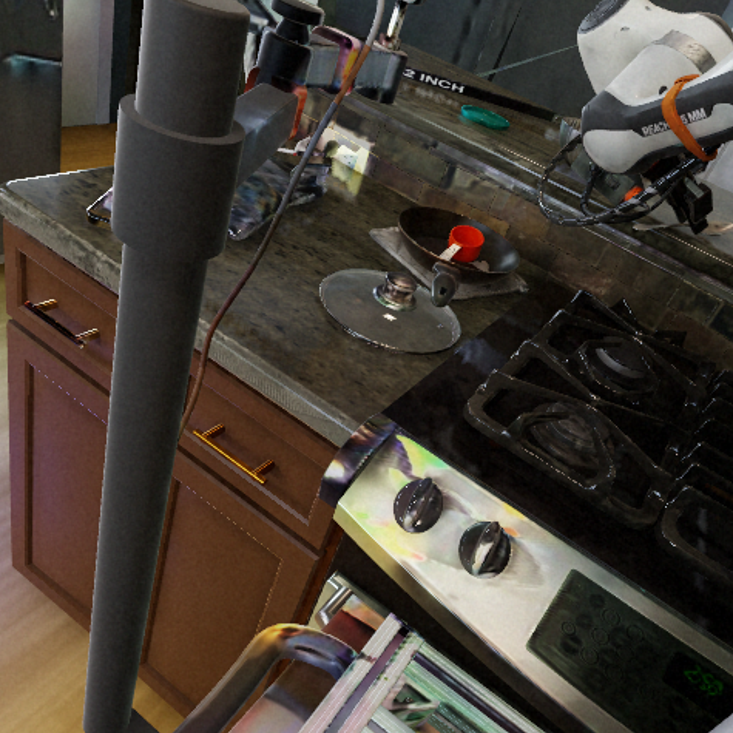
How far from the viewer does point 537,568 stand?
0.60m

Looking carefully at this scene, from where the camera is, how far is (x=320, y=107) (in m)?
1.28

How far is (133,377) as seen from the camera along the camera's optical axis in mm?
280

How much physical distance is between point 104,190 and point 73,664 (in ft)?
3.05

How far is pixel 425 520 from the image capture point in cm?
61.9

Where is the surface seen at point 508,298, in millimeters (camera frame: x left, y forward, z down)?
(-219, 1028, -104)

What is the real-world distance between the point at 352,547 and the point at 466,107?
819mm

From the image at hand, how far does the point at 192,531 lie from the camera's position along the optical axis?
3.031 feet

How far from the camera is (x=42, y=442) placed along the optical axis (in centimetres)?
105.4

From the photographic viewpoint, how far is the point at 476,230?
106.6 cm

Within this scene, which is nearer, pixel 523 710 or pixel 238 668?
pixel 238 668

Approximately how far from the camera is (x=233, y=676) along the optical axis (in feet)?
1.61

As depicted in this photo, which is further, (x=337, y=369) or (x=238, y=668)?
(x=337, y=369)

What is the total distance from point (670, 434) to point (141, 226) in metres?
0.68

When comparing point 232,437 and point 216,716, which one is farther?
point 232,437

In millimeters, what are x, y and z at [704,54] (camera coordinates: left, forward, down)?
(-350, 697, -321)

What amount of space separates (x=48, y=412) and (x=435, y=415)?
624mm
